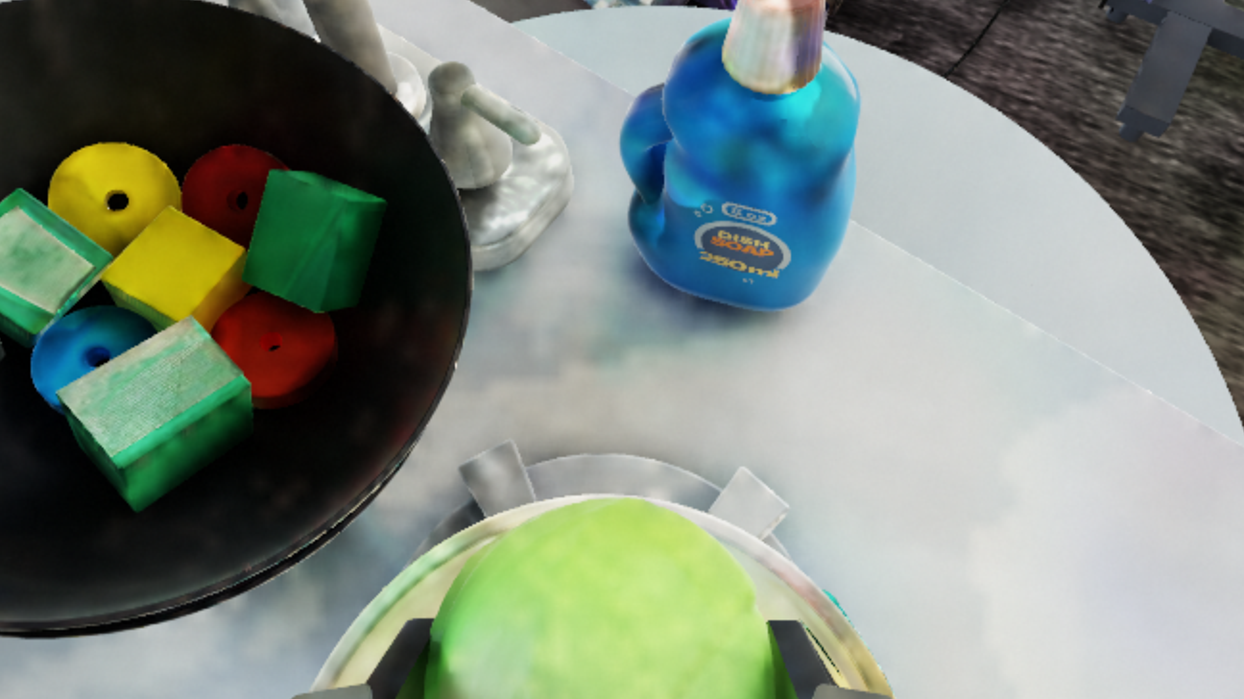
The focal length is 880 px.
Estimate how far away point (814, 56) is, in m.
0.215
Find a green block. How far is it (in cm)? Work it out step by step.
Location: (285, 254)
Endpoints: (294, 303), (330, 178)
Span in pixels = √((330 − 294)² + (303 − 178)²) = 130 px
Real span ≈ 3.9 cm
Distance from the camera = focal length × real span / span in pixels = 880 × 3.9 / 130 = 26.4 cm
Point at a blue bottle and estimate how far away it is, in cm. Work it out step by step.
Location: (709, 200)
Endpoints: (619, 134), (853, 191)
Span in pixels = √((853 − 619)² + (191 − 134)²) = 241 px
Real span ≈ 7.0 cm
Distance from the camera = focal length × real span / span in pixels = 880 × 7.0 / 241 = 25.6 cm
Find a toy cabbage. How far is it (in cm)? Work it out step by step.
Location: (611, 625)
Endpoints: (424, 693), (775, 693)
Span in pixels = 775 − 424 = 351 px
Real span ≈ 5.6 cm
Distance from the camera = focal length × real span / span in pixels = 880 × 5.6 / 351 = 14.0 cm
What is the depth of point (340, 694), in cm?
10.9
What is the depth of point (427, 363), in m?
0.250
